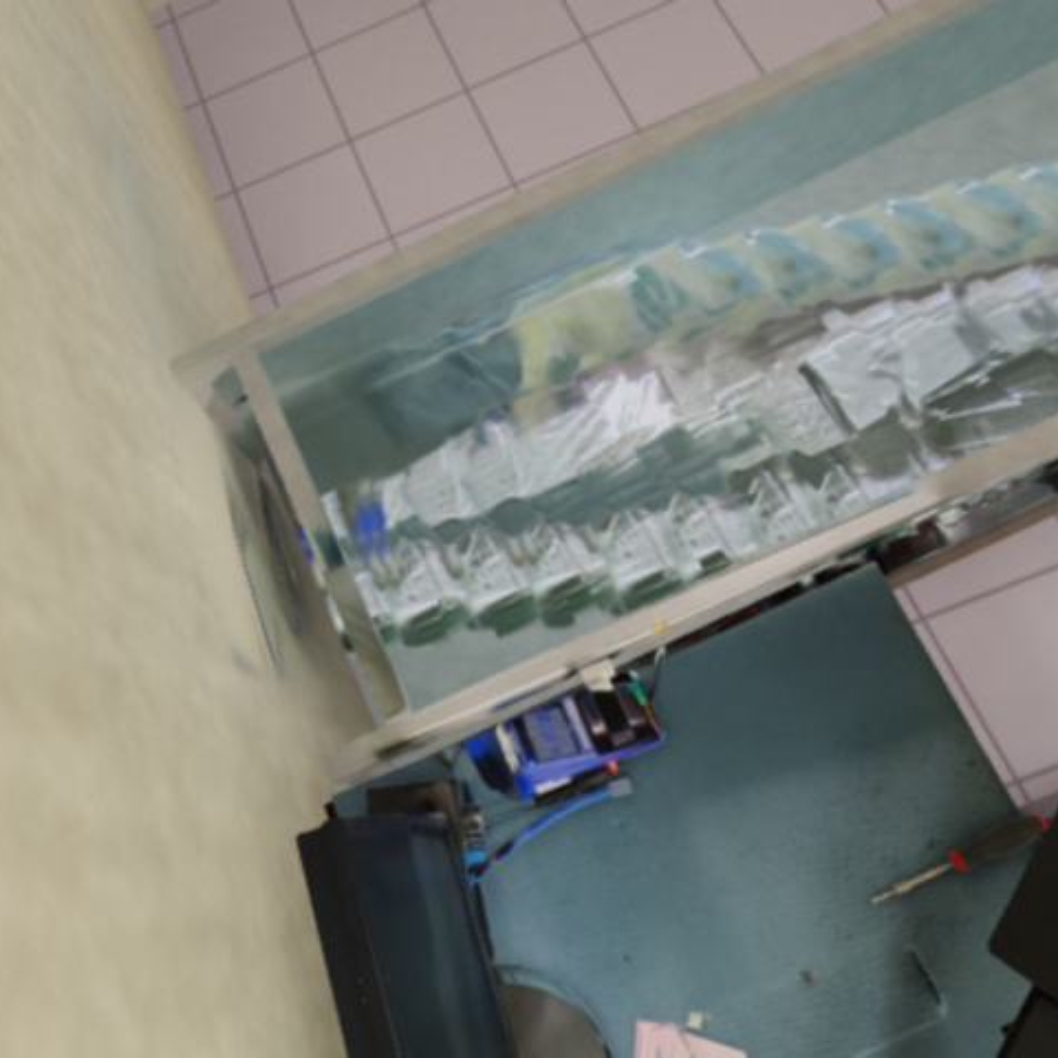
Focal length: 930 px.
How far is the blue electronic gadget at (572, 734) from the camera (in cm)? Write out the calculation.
Physical size ≈ 14.9 cm
Edges: (509, 766), (647, 697)
Size in the image = √((647 - 509)² + (766 - 697)²) = 154 px
Distance from the camera = focal length · physical size / size in the image = 930 · 14.9 / 154 = 90.0 cm
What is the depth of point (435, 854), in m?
0.771
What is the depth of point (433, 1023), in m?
0.614
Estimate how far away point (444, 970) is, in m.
0.679
